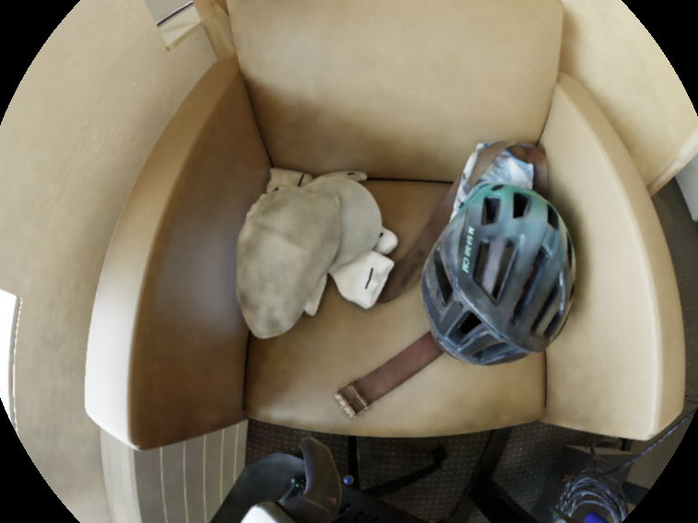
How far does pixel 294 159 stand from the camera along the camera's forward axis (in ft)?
1.623

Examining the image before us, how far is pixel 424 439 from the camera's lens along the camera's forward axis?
0.697 m

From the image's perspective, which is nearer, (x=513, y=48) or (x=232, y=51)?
(x=513, y=48)

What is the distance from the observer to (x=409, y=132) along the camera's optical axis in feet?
1.340

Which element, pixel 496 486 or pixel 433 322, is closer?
pixel 433 322

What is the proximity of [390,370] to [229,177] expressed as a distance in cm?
37.4

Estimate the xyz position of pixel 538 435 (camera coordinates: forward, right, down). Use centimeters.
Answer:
(63.3, 71.2, 65.9)

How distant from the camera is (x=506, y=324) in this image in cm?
22.3

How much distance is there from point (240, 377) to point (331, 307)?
0.199 meters

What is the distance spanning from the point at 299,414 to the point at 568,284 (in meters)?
0.422

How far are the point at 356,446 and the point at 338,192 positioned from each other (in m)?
0.700

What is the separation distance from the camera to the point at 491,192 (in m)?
0.294

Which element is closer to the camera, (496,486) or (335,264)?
(335,264)

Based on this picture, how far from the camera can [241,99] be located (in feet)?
1.140

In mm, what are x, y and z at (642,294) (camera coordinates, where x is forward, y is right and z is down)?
(166, 356, 40)

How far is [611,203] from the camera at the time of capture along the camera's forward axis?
0.719 ft

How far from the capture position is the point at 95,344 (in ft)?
0.586
